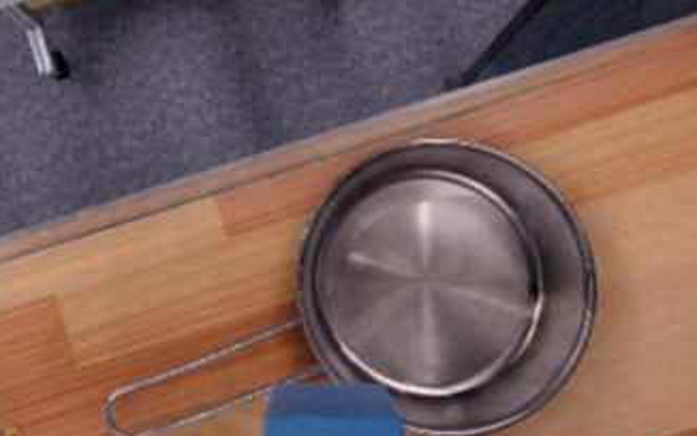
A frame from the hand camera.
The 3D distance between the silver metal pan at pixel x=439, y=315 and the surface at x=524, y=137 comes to 7.7cm.
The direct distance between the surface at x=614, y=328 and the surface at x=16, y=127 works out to 85.2cm.
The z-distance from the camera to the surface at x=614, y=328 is 21.4cm.
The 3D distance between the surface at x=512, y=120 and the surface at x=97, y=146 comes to 73.0cm.
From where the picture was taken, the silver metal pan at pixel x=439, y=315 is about 20.7cm away.
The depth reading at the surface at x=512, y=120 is 21.6cm.
